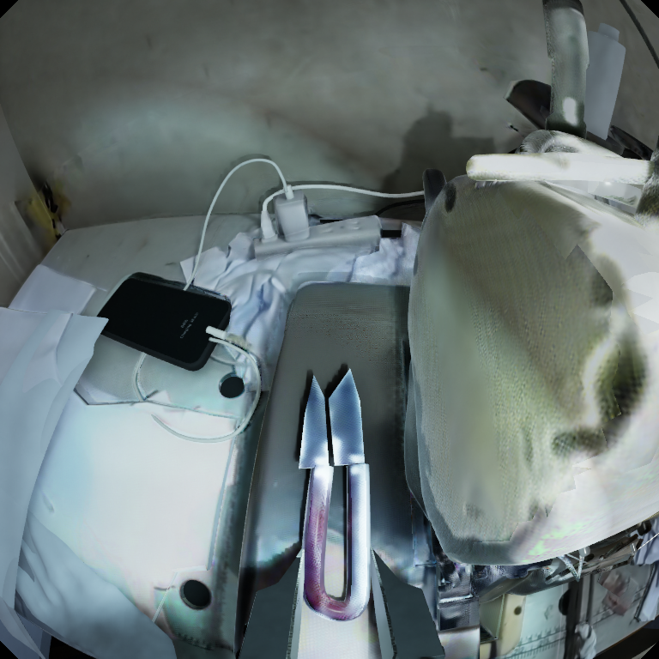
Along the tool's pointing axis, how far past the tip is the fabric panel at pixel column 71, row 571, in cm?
3.0 centimetres
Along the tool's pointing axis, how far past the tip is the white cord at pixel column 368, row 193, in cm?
22.4 centimetres
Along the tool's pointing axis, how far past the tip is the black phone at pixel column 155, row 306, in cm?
19.6 centimetres
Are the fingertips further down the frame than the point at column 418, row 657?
no
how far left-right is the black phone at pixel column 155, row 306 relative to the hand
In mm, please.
left: 187 millimetres
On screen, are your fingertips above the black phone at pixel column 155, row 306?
no
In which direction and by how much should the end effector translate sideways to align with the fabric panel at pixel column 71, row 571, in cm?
left: 20.7 centimetres
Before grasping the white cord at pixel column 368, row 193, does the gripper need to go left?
no
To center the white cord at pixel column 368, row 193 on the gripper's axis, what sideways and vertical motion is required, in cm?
right: 4.0 centimetres, then up: 23.3 centimetres
